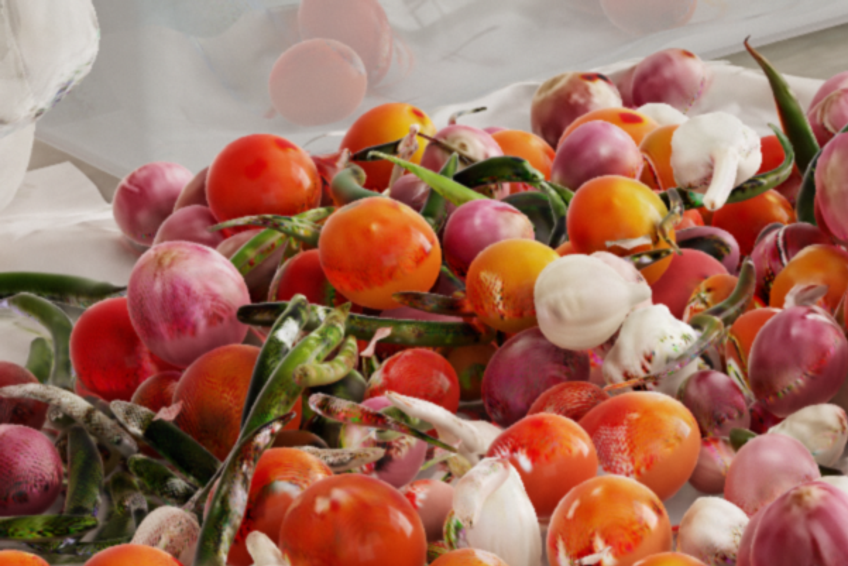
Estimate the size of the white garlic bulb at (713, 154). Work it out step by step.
Physical span ≈ 3.7 cm
Edges: (685, 190), (740, 120)
Span in pixels = √((740 − 685)² + (190 − 120)²) = 89 px
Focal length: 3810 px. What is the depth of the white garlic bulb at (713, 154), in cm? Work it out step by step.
Distance from the camera = focal length × physical span / span in pixels = 3810 × 3.7 / 89 = 158.4 cm
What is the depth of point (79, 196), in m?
1.860
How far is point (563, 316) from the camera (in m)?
1.474
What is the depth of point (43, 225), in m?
1.787
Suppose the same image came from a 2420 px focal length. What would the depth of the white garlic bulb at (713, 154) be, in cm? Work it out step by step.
Distance from the camera = focal length × physical span / span in pixels = 2420 × 3.7 / 89 = 100.6 cm
